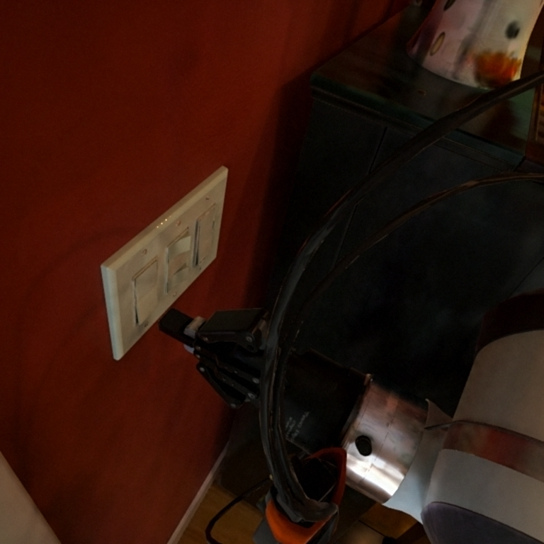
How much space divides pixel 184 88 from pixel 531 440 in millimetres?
305

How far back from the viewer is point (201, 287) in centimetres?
53.1

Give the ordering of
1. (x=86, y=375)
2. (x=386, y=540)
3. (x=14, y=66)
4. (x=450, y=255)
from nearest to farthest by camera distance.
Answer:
(x=14, y=66), (x=86, y=375), (x=450, y=255), (x=386, y=540)

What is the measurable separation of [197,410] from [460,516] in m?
0.65

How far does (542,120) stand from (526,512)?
418 millimetres

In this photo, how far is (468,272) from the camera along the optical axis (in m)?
0.52

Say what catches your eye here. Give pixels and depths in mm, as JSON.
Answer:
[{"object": "switch plate", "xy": [122, 297], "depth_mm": 349}, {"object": "light switch", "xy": [150, 299], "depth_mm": 393}]

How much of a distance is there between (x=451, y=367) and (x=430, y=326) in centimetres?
7.6

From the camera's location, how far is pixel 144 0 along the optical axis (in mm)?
240

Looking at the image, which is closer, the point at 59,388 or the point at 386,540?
the point at 59,388

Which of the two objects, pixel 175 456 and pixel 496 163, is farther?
pixel 175 456

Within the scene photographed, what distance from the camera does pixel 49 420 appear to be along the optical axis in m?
0.35

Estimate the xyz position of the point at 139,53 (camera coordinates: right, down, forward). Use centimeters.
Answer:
(-7.7, -12.6, 25.5)

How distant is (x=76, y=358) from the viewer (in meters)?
0.34

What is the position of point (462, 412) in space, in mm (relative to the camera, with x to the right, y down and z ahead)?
(117, 87, 271)

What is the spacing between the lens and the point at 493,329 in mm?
288

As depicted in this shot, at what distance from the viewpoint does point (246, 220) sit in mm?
576

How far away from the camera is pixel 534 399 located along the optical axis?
0.24m
